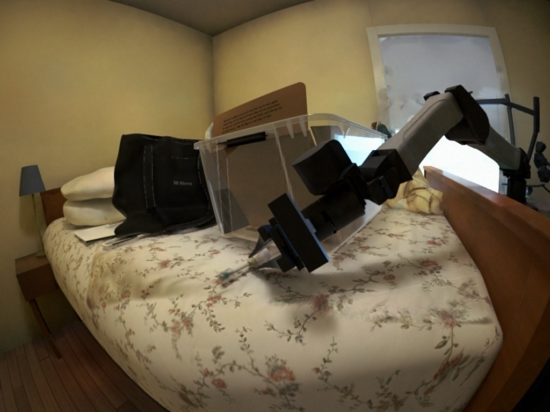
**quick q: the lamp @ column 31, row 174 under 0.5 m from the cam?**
No

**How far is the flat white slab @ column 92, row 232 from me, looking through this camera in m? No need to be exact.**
0.73

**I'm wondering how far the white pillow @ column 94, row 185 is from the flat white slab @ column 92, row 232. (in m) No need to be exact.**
0.20

